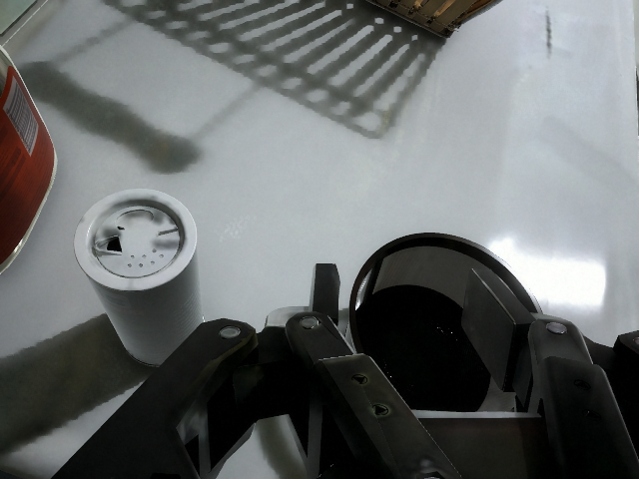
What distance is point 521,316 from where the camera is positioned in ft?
0.44

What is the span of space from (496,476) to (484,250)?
173 mm

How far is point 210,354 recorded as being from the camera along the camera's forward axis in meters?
0.11

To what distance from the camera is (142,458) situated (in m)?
0.08

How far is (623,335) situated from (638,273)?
0.23 meters

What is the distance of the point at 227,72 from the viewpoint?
0.34 m

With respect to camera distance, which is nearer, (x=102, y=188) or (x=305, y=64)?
(x=102, y=188)

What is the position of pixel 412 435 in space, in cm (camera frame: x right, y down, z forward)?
(1.4, 3.0, 8.0)

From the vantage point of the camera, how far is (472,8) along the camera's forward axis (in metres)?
0.38

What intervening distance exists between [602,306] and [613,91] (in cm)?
19.0

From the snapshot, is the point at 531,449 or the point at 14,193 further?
the point at 14,193

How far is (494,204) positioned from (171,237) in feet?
0.71

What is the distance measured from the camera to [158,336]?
8.13 inches

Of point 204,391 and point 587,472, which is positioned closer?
point 587,472

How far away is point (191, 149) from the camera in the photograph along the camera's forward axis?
0.30 metres

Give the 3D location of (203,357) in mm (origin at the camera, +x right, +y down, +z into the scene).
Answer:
(-24, 24, 105)

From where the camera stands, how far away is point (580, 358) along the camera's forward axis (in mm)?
110
